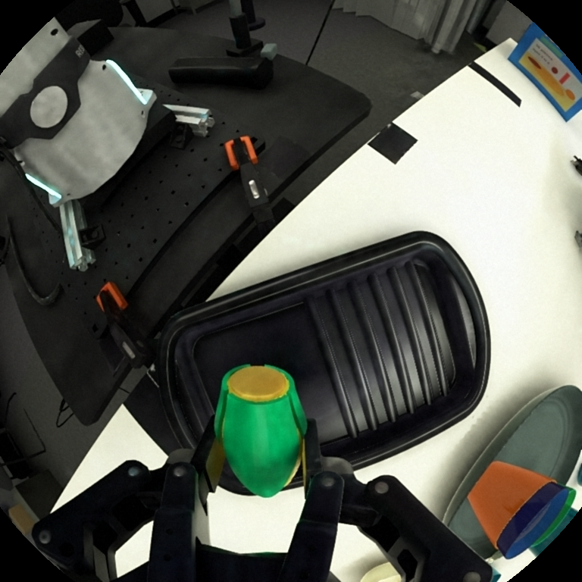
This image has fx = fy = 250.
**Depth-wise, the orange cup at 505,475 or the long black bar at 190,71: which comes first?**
the orange cup

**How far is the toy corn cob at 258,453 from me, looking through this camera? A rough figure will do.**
9 cm

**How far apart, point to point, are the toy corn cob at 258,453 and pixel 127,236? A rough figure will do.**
26 cm

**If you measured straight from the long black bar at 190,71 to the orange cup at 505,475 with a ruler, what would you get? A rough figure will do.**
60 cm

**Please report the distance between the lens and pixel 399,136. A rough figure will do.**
20 cm

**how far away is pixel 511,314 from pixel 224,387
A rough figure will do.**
26 cm

